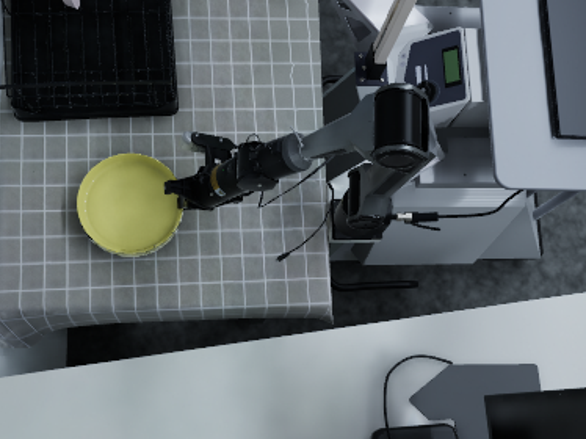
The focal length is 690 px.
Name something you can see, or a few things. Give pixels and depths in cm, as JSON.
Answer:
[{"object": "yellow plate", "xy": [112, 198], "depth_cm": 123.7}]

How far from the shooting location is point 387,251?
1.791 metres

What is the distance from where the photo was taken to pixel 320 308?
1.258m

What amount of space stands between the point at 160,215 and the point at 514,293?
1.268 metres

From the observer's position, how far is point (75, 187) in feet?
4.121

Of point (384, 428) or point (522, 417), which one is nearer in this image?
point (522, 417)

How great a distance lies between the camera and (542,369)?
128.0cm

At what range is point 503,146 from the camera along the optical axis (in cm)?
133.1

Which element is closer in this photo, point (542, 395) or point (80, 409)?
point (542, 395)

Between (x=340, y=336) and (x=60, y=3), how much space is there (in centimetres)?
81.7

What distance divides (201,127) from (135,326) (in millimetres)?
806

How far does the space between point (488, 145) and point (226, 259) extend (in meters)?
0.623

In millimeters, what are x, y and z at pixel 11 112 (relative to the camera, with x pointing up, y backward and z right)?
(194, -1278, -514)

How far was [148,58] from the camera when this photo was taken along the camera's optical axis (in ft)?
4.362

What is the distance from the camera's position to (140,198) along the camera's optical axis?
124.4cm

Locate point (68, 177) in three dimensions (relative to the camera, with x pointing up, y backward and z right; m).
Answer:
(0.073, -1.258, -0.408)

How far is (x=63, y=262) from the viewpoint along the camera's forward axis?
1.215 m

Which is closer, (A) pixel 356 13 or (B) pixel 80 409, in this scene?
(B) pixel 80 409
